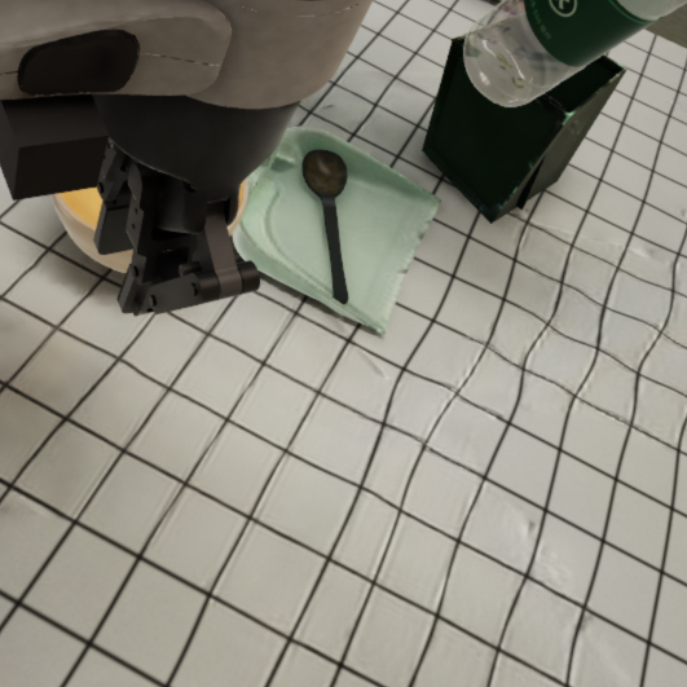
[request] So how far away from us is the clear bottle @ (542, 23) in this picture?
[reply] 511 mm
[request] Depth to the black spoon @ (322, 168), please.
[reply] 669 mm
[request] From the camera's viewpoint, is the spot at pixel (674, 564) closer in than the spot at pixel (527, 682)?
[reply] No
[request] How far does the camera sit from the spot at pixel (401, 512)?
[reply] 516 mm
